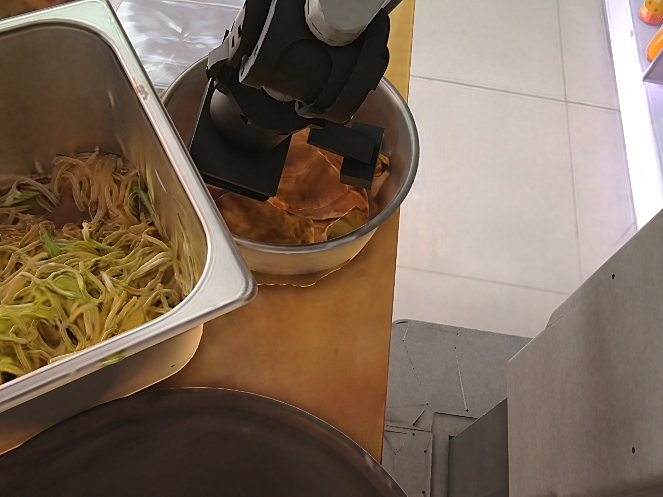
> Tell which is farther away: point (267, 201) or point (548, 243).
point (548, 243)
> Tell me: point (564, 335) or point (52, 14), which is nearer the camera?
point (52, 14)
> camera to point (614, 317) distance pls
18.9 inches
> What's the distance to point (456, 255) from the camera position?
55.7 inches
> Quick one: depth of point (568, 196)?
60.1 inches
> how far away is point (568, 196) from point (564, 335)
41.4 inches
